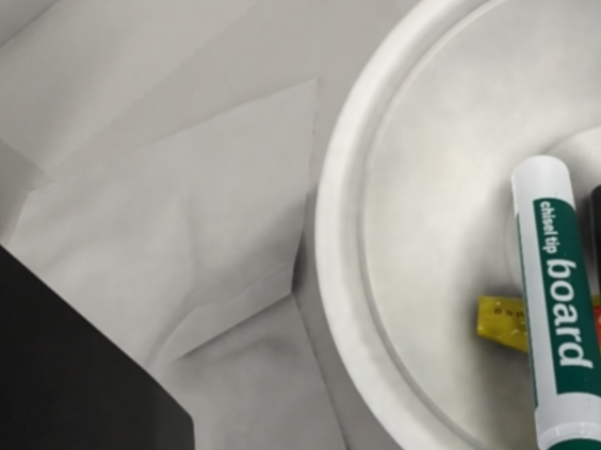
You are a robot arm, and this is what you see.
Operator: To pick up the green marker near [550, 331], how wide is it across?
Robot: 1.7 cm.
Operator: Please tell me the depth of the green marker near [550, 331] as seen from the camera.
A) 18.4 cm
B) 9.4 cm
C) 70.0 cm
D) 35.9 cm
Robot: A
